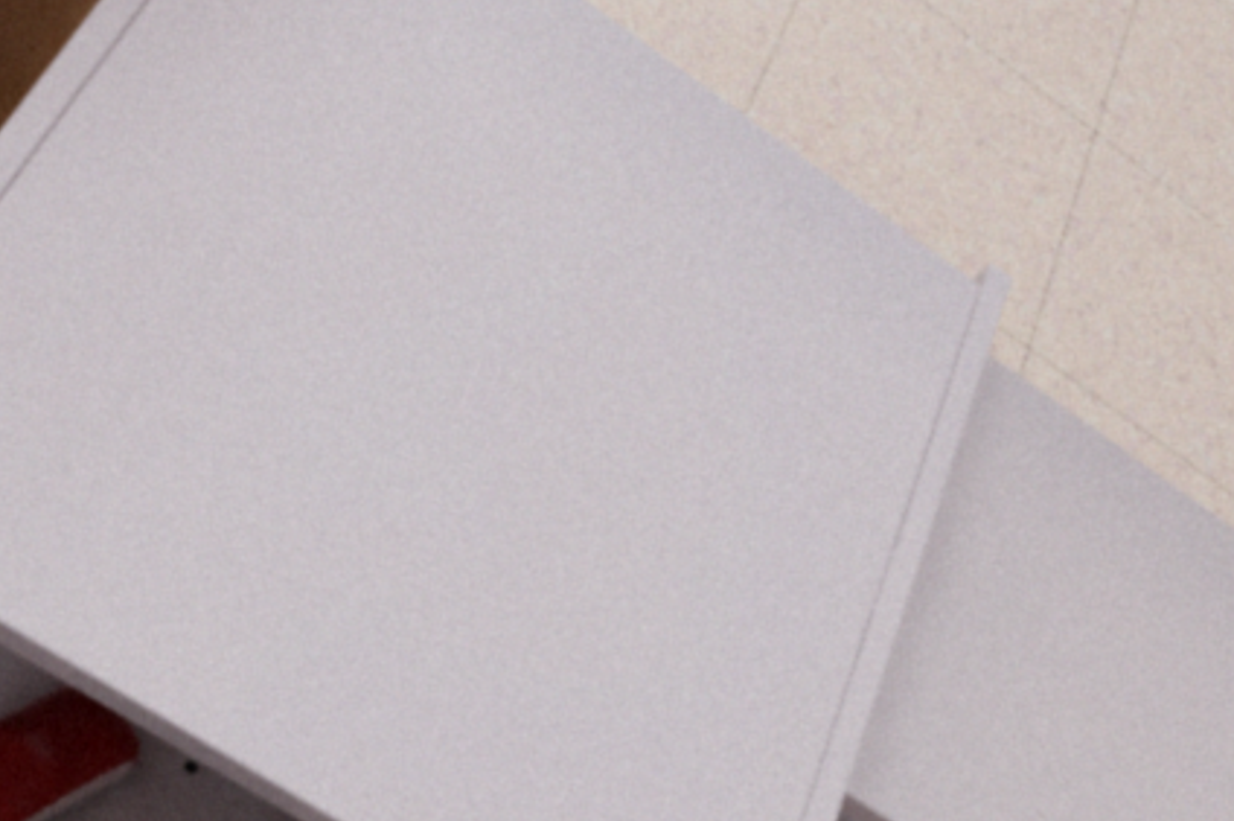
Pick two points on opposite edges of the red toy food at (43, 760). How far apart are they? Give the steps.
Physical span ≈ 3.4 cm
Edge pixels: (15, 710), (69, 806)
Apparent span = √((69 − 15)² + (806 − 710)²) = 110 px
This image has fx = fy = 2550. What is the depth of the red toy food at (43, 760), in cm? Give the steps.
Distance = focal length × physical span ÷ apparent span = 2550 × 3.4 ÷ 110 = 78.8 cm
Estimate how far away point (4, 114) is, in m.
0.80
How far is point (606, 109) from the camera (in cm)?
71.6
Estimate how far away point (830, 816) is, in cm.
64.5
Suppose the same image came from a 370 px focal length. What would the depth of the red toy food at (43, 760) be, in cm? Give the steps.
Distance = focal length × physical span ÷ apparent span = 370 × 3.4 ÷ 110 = 11.4 cm
